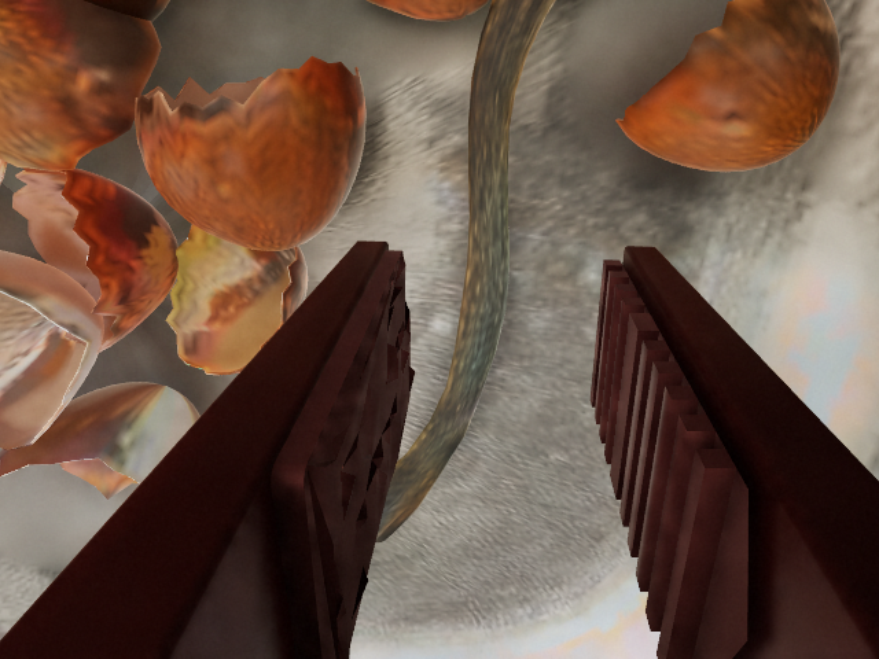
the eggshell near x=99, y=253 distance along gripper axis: 44 mm
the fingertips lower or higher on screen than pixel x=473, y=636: higher
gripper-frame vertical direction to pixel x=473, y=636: down
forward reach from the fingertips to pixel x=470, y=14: 85 mm
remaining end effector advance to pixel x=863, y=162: 64 mm
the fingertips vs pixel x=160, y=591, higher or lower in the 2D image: higher
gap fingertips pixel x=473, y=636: 182 mm
